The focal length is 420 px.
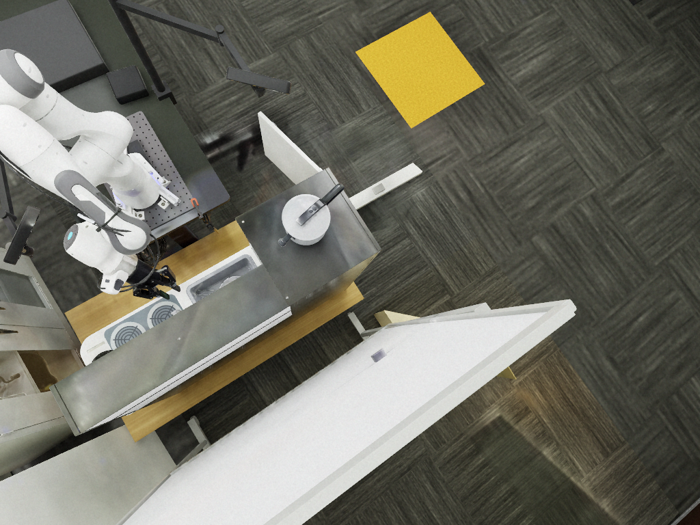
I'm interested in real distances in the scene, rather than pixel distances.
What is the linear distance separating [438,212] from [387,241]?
367 mm

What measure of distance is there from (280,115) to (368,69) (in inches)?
25.38

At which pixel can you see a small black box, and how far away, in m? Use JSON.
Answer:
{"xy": [130, 88], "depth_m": 1.634}

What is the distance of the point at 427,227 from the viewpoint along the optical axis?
247.3 centimetres

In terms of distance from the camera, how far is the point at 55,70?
62.99 inches

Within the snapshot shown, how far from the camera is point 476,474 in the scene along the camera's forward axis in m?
2.24

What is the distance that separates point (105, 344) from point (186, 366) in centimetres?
51.6

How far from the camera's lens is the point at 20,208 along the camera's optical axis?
2207 millimetres

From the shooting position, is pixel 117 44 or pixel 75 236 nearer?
pixel 75 236

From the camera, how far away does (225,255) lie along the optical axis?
80.17 inches

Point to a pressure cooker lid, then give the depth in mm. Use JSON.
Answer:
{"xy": [297, 212], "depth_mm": 1094}

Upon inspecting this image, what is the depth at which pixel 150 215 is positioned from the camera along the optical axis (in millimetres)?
1588

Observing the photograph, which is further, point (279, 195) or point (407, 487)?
point (407, 487)

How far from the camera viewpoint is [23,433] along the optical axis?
1.39 metres

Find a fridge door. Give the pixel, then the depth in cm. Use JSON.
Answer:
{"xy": [276, 141], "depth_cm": 131.0}

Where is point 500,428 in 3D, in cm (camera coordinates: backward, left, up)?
(-230.1, -83.1, -91.7)

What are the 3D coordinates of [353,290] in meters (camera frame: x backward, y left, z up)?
(-2.082, -0.019, -0.138)

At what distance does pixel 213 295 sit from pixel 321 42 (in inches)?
82.89

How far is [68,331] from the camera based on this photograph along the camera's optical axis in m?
2.08

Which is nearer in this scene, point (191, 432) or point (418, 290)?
point (191, 432)
